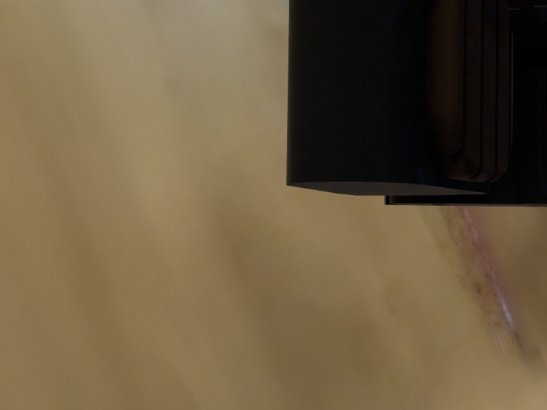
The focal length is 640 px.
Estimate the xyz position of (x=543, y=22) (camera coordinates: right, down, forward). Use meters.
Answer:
(0.028, -0.019, 0.066)

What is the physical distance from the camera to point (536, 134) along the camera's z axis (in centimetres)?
6.6

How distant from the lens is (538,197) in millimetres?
66

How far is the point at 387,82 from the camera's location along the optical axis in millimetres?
46

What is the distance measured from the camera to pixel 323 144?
4.7 cm

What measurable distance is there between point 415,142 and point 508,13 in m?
0.020

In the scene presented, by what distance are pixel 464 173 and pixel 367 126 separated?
1.0 centimetres

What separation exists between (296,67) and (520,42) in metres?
0.037

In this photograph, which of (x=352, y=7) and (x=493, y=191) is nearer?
(x=352, y=7)

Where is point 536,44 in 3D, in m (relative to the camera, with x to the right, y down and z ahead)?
(0.031, -0.019, 0.074)

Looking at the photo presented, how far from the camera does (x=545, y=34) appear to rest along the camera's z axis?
7.0 cm

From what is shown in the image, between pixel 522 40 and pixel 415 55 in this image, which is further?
pixel 522 40

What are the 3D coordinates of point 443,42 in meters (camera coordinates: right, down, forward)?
(0.013, -0.012, 0.048)

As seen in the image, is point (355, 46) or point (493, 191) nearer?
point (355, 46)

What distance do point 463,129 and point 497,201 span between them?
0.072ft

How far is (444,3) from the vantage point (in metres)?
0.048

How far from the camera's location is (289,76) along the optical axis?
5.1 cm

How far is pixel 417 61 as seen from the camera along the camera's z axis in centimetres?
4.8

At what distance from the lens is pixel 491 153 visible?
5.5 centimetres
